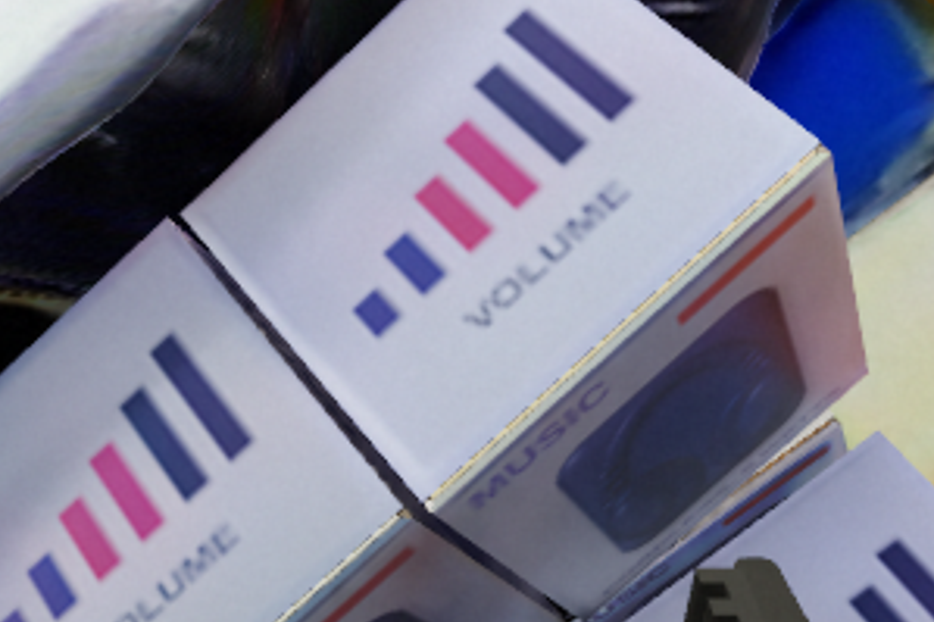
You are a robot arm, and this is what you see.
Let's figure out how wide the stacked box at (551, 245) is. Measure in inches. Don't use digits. Four inches
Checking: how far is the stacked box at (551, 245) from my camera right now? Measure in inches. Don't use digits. Ten inches
